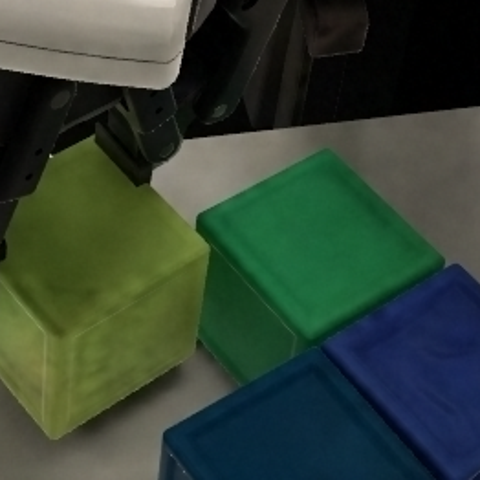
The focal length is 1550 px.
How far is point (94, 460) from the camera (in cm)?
47.2
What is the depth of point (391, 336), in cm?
44.1
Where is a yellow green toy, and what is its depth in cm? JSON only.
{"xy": [103, 325], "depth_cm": 43.4}
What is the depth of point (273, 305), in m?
0.45
